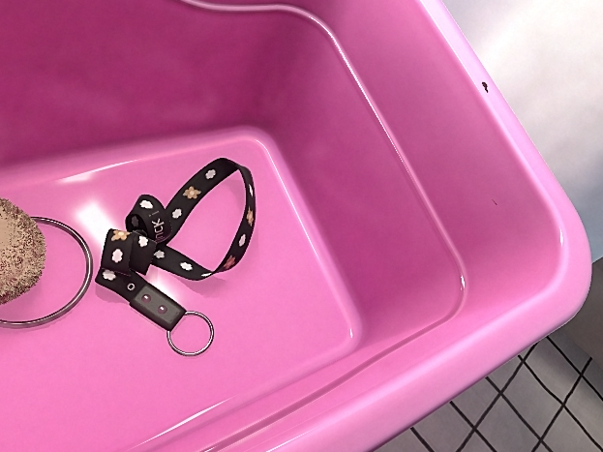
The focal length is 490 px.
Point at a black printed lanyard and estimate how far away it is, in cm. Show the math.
Pixel: (164, 223)
Edge pixels: (126, 227), (233, 267)
Size in the image = √((233 - 126)² + (267 - 227)²) = 114 px
Actual size ≈ 7.6 cm
Distance = focal length × actual size / size in the image = 490 × 7.6 / 114 = 32.7 cm
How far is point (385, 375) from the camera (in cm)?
17.4
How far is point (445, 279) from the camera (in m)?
0.279
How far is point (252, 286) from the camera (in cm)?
35.4
